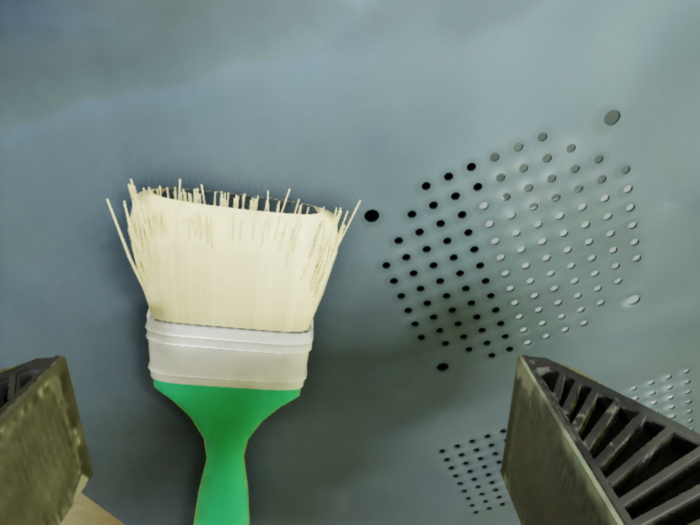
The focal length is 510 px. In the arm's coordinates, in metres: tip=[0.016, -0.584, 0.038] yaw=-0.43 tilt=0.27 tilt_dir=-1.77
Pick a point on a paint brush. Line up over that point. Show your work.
Paint brush: at (230, 377)
Going straight down, the gripper lands at: (303, 258)
Error right in the image ≈ -0.028 m
Error up in the image ≈ -0.049 m
Image right, in the arm's axes = (cos(yaw), sin(yaw)) = (cos(-0.43), sin(-0.43)) = (0.909, -0.417)
Image up, in the arm's axes = (-sin(yaw), cos(yaw)) = (0.417, 0.909)
Move = error right * image right + error up * image up = -0.028 * (0.909, -0.417) + (-0.049) * (0.417, 0.909) = (-0.046, -0.033) m
Goal = tip + move = (0.016, -0.584) + (-0.046, -0.033) = (-0.030, -0.617) m
Length of the move = sqrt((-0.046)^2 + (-0.033)^2) = 0.057 m
Lined up before moving (within 0.02 m)? 0.057 >= 0.02, so no
